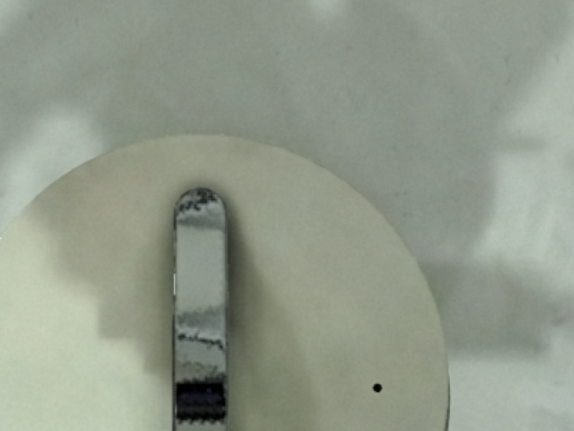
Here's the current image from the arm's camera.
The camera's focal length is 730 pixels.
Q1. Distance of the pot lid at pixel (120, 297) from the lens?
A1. 30.1 centimeters

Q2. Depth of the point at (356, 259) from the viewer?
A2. 31.4 centimeters

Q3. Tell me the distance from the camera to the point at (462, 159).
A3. 43.7 centimeters

